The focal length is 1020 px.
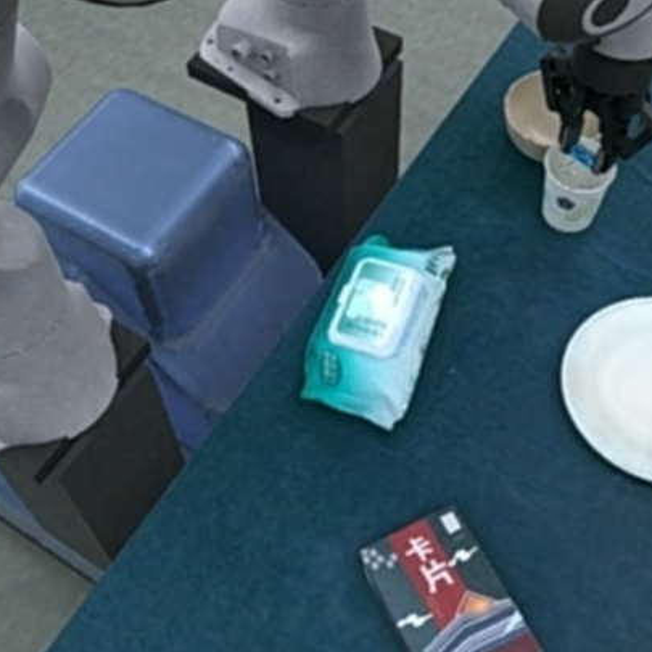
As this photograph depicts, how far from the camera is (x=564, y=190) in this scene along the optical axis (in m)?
1.021

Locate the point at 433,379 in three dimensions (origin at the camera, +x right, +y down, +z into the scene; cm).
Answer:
(10.5, 5.2, 99.8)

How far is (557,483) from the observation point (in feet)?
3.077

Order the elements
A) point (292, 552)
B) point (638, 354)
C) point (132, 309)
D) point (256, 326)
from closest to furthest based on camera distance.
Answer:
point (292, 552), point (638, 354), point (132, 309), point (256, 326)

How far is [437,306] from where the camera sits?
1010 millimetres

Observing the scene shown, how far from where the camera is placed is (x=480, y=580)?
2.868 feet

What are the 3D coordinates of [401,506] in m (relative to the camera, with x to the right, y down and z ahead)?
(0.069, 0.163, 0.932)

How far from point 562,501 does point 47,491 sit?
0.516 m

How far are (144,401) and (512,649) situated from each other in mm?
434

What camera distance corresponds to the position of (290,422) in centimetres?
97.9

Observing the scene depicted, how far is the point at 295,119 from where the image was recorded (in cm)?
117.2

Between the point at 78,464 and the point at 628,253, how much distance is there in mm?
600

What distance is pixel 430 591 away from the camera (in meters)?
0.871

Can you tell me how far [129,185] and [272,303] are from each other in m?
0.260

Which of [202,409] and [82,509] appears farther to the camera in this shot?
[202,409]

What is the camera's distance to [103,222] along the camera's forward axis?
42.34 inches

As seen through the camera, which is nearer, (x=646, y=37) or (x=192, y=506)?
(x=646, y=37)
